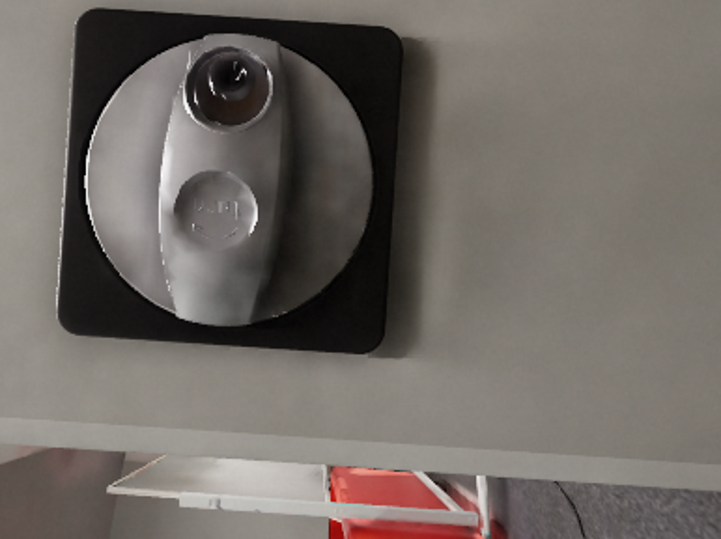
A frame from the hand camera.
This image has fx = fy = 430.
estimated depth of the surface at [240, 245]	0.097 meters.
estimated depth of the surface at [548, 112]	0.118 meters.
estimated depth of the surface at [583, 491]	1.683 meters.
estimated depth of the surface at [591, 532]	1.647 meters.
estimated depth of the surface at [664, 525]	1.342 meters.
